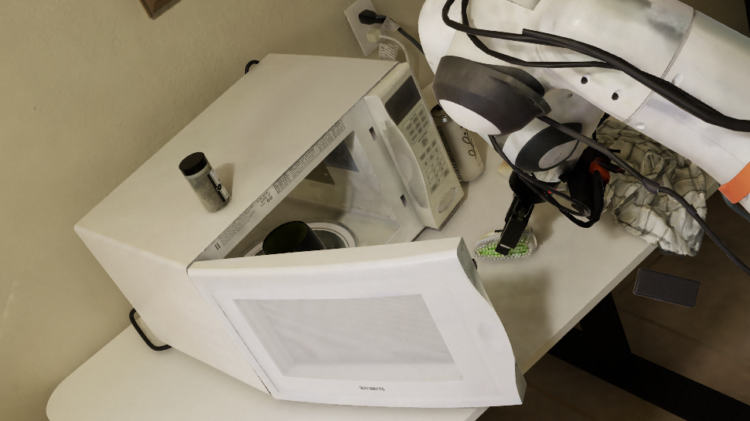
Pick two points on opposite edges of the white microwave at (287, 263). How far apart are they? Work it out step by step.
True size ≈ 64.0 cm
Edge pixels: (129, 316), (458, 208)
Size in pixels = sqrt((458 - 129)^2 + (316 - 208)^2) = 346 px
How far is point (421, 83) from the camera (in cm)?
210.7
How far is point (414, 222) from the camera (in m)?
1.641
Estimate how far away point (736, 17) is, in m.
2.717
